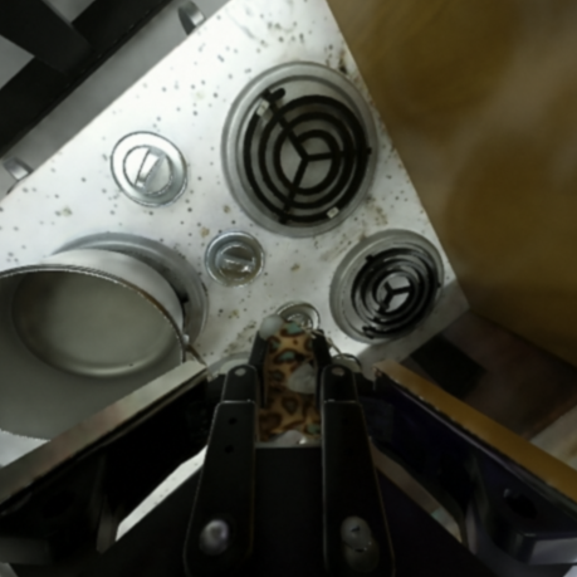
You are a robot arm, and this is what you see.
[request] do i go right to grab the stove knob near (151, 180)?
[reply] Nope.
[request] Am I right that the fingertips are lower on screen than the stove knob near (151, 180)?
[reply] Yep.
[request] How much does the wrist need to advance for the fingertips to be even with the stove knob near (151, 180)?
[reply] 8.0 cm.
